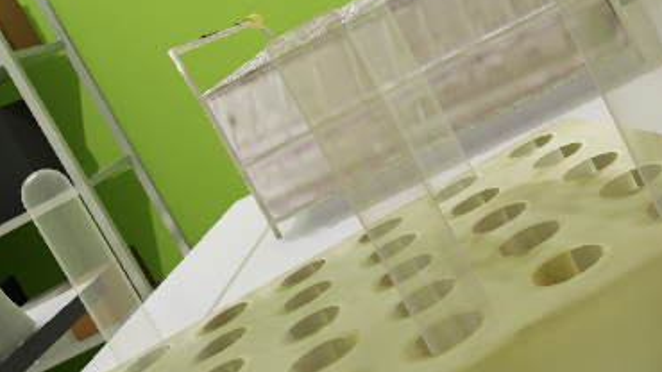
(1) How much distance separates the camera from the clear tube at (655, 104) (meters)?
Solution: 0.135 m
(2) Which is farther from the spot the photo was taken from, the spot at (258, 99) or the spot at (632, 353)?
Solution: The spot at (258, 99)
(3) Quick one: depth of the spot at (253, 167) (meters)?
Solution: 0.416 m
(4) Quick one: depth of the spot at (509, 165) (meters)?
Solution: 0.223 m
(5) What is the depth value of the spot at (347, 251) (meters)?
Solution: 0.226 m
(6) How much distance separates the camera from the spot at (317, 177) (meters)?
Solution: 0.412 m
